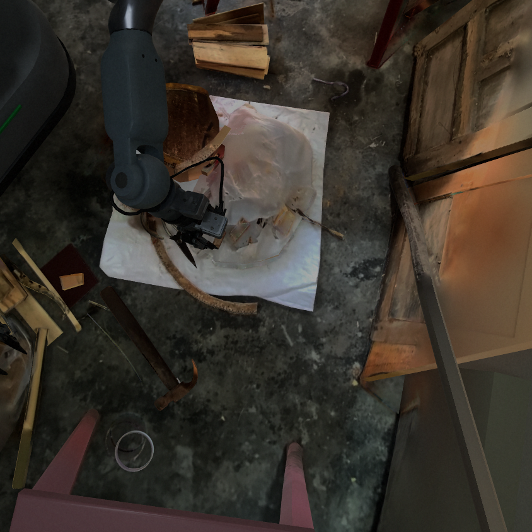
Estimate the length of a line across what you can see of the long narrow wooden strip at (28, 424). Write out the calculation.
Physical size ≈ 33.8 cm
Opposite edges: (18, 488), (44, 328)
Apparent size = √((44 - 18)² + (488 - 328)²) = 162 px
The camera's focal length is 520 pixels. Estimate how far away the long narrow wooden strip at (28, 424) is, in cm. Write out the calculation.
Depth = focal length · physical size / apparent size = 520 · 33.8 / 162 = 108.5 cm
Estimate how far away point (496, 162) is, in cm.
100.2
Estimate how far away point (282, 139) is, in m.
1.233
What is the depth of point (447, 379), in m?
0.861
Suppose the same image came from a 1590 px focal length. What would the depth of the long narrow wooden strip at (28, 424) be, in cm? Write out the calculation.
Depth = focal length · physical size / apparent size = 1590 · 33.8 / 162 = 331.7 cm
